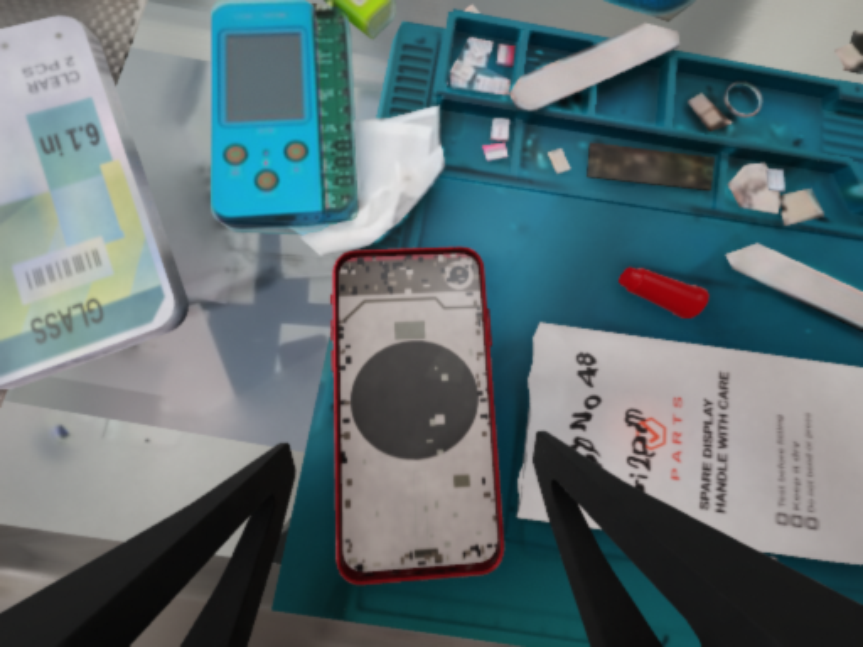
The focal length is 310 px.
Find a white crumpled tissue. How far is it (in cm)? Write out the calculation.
Position in the image: (410, 140)
Endpoints: (349, 250), (414, 111)
Apparent size = √((414 - 349)² + (250 - 111)²) = 153 px
Physical size ≈ 7.8 cm
Distance from the camera = focal length · physical size / apparent size = 310 · 7.8 / 153 = 15.8 cm
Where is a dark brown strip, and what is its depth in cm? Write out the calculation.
Position in the image: (681, 174)
Endpoints: (588, 159), (712, 173)
Apparent size = √((712 - 588)² + (173 - 159)²) = 125 px
Physical size ≈ 6.7 cm
Distance from the camera = focal length · physical size / apparent size = 310 · 6.7 / 125 = 16.6 cm
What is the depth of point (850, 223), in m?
0.166
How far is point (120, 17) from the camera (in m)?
0.165
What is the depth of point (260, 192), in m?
0.146
